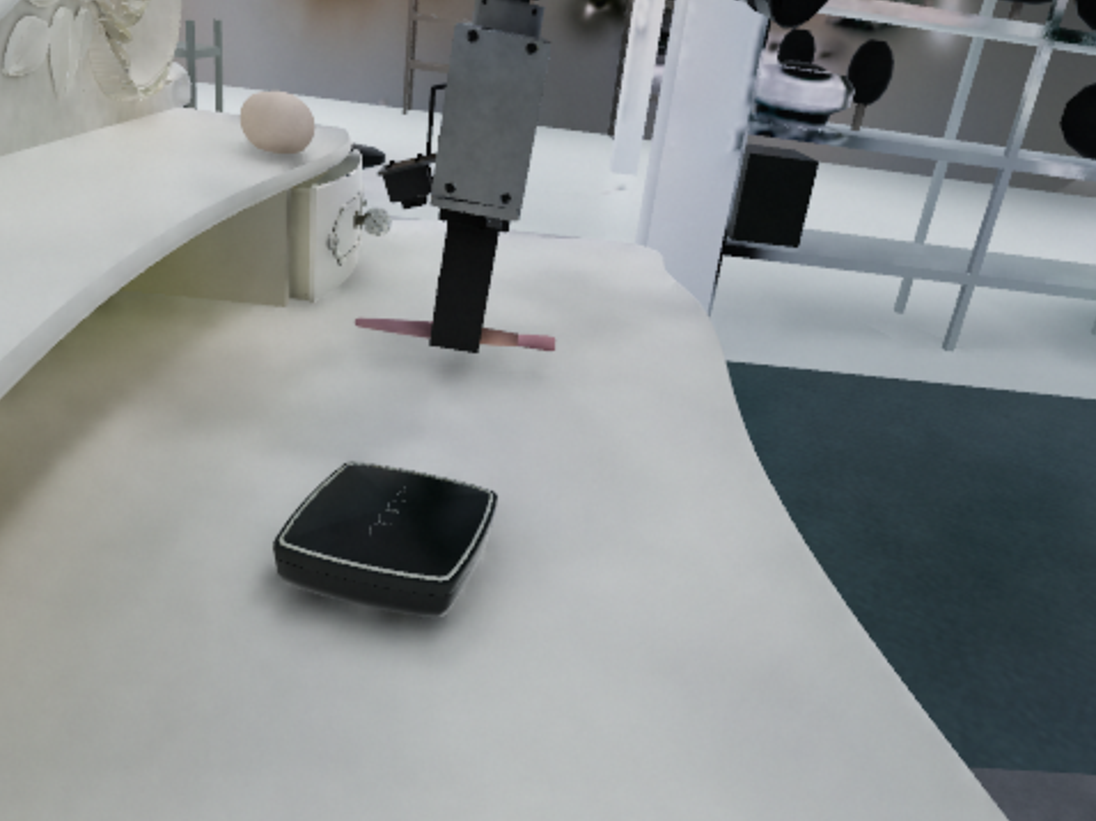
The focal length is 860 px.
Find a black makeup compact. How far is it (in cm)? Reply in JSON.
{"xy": [372, 558], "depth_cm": 29.1}
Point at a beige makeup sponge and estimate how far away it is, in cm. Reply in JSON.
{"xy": [264, 115], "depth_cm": 52.8}
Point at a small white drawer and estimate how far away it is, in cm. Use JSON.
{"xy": [312, 248], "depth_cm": 56.1}
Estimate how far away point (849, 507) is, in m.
1.984
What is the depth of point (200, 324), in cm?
51.6
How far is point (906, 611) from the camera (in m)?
1.635
